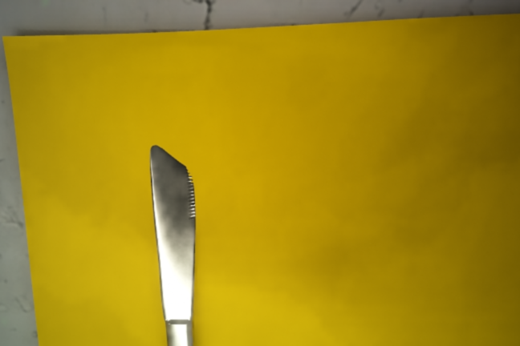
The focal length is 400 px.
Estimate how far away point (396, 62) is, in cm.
12.9
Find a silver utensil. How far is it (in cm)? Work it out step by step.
Location: (175, 220)
Endpoints: (156, 246), (194, 243)
Apparent span = sqrt((194 - 156)^2 + (246 - 243)^2) = 38 px
True span: about 1.4 cm
Distance = focal length * true span / apparent span = 400 * 1.4 / 38 = 14.7 cm
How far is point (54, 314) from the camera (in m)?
0.15
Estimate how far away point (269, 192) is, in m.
0.14
